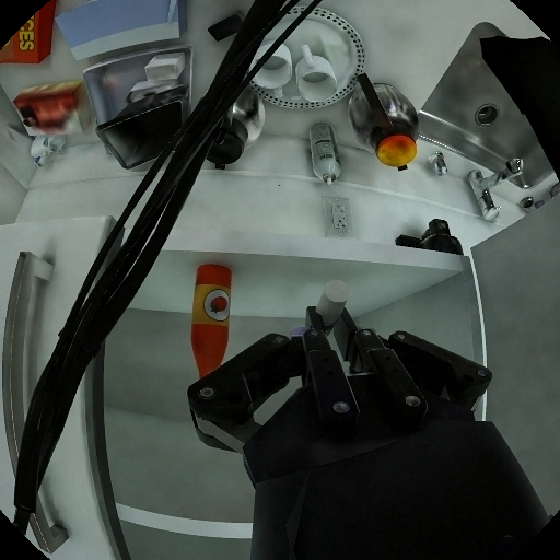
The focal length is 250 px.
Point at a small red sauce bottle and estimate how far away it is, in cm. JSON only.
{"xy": [216, 324], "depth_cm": 18.7}
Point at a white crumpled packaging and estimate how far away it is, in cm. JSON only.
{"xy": [47, 143], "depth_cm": 43.5}
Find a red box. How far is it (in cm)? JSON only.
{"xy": [65, 111], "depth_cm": 35.5}
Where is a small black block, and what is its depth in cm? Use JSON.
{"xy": [233, 26], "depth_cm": 27.5}
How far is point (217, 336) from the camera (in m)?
0.185
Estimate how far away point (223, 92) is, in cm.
6.6
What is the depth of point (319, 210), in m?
0.571
